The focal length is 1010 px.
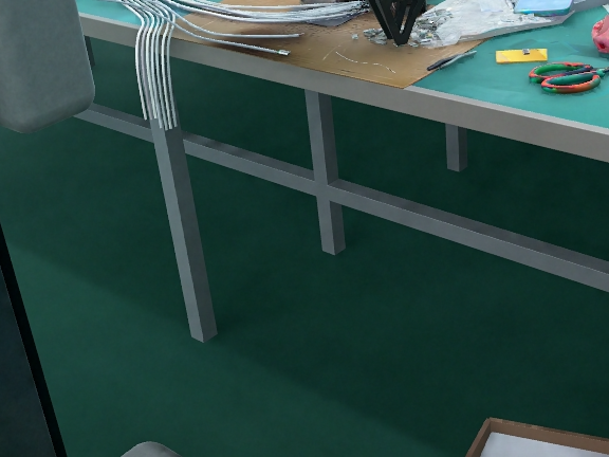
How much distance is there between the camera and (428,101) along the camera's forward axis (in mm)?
1162

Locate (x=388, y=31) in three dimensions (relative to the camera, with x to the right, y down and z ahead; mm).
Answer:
(108, -254, 1301)

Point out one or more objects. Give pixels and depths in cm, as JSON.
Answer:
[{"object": "red handled scissors", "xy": [551, 83], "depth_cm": 113.5}]

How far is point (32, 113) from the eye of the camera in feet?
2.979

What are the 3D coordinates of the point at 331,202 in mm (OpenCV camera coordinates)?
(61, -59, 2301)

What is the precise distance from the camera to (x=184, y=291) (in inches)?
81.66

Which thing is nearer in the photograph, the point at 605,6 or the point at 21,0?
the point at 21,0

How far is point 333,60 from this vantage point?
1284 mm

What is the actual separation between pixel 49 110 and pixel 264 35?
0.522 meters

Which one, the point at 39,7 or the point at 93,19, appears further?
the point at 93,19

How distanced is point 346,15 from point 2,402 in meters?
0.720

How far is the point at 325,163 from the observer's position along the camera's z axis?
224.9cm

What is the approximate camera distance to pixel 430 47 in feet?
4.211

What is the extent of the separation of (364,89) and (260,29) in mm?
267

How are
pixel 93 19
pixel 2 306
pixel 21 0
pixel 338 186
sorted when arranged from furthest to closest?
1. pixel 338 186
2. pixel 93 19
3. pixel 2 306
4. pixel 21 0

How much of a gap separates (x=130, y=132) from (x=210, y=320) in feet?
2.684

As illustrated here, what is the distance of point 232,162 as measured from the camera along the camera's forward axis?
2.482 metres

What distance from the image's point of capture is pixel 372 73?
4.038ft
